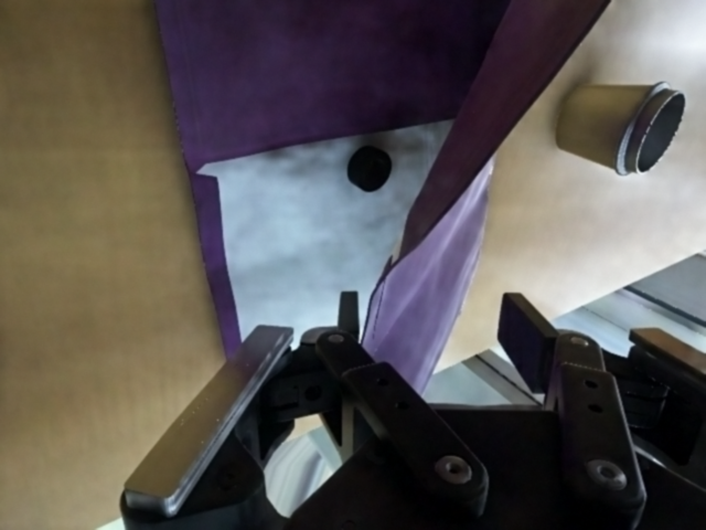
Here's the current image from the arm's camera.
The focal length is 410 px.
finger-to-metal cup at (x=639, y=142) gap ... 25.7 cm
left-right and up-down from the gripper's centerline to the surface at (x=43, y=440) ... left by 19.2 cm and down by 8.1 cm
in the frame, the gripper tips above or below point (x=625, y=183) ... below
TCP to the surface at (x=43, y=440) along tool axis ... 1.2 cm
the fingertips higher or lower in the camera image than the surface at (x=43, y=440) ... higher
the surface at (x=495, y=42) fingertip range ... 11.0 cm
